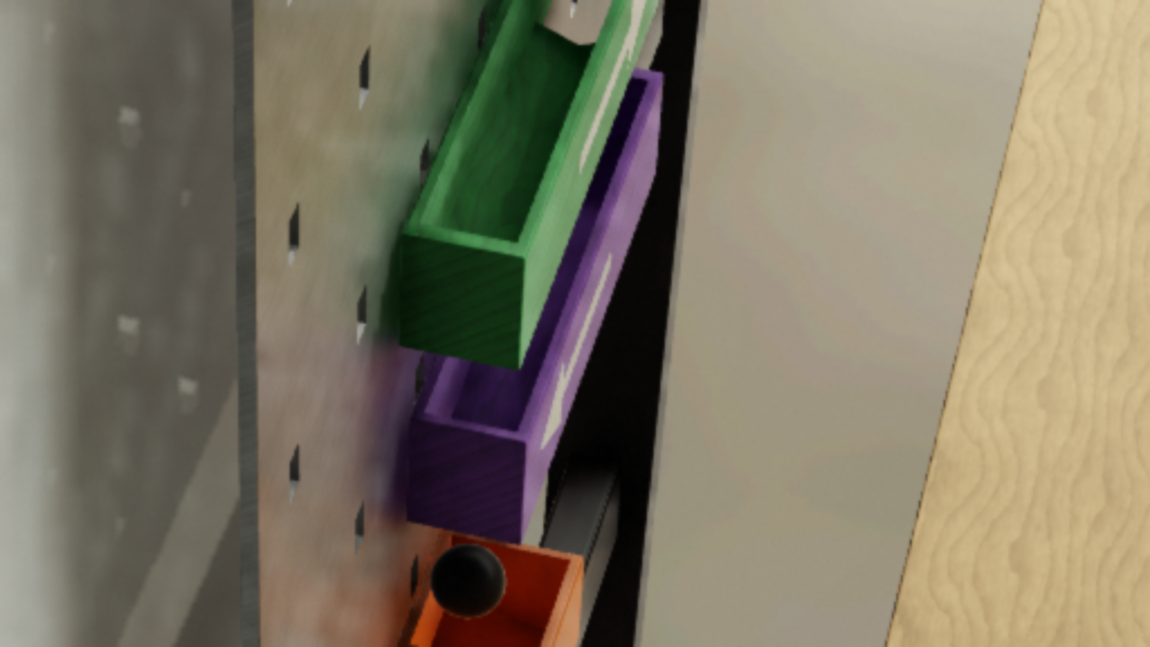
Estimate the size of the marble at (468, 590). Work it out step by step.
Real size ≈ 1.8 cm
Opposite edges: (468, 543), (468, 619)
Size in pixels = 619 − 543 = 76 px
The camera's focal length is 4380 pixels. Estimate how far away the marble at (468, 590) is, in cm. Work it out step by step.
Distance from the camera = focal length × real size ÷ size in pixels = 4380 × 1.8 ÷ 76 = 103.7 cm
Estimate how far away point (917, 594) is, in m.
1.134
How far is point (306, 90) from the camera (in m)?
0.838
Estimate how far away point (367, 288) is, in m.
0.932
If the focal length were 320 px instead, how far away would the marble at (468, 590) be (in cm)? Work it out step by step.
Distance from the camera = focal length × real size ÷ size in pixels = 320 × 1.8 ÷ 76 = 7.6 cm
